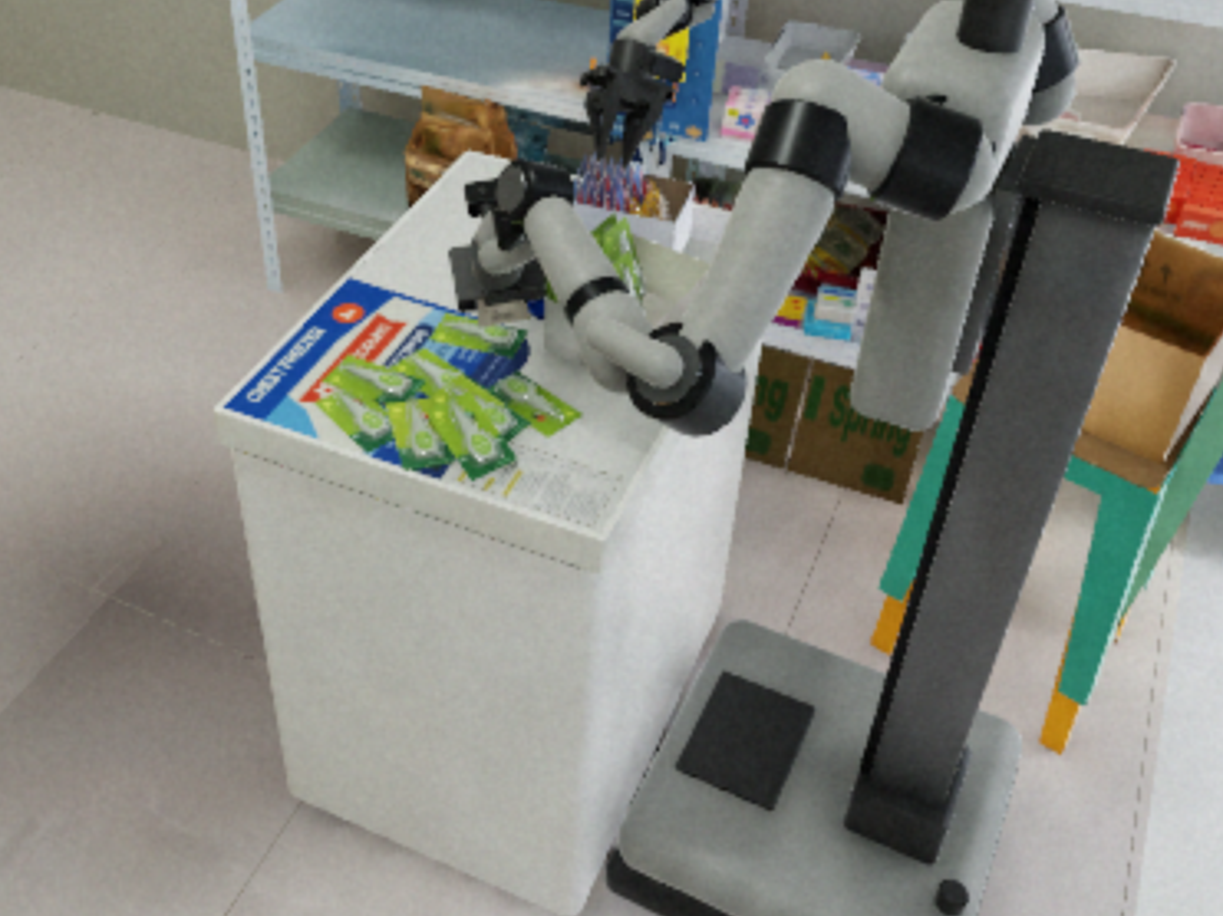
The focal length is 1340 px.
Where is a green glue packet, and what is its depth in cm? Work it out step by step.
Location: (387, 380)
Opposite edges: (334, 369), (413, 395)
Size in pixels = sqrt((413 - 334)**2 + (395 - 369)**2) = 83 px
Physical size ~ 10.8 cm
Distance = focal length * physical size / size in pixels = 1340 * 10.8 / 83 = 174.4 cm
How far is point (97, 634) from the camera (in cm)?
241.6
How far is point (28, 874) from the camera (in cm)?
205.1
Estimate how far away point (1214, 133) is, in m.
2.401
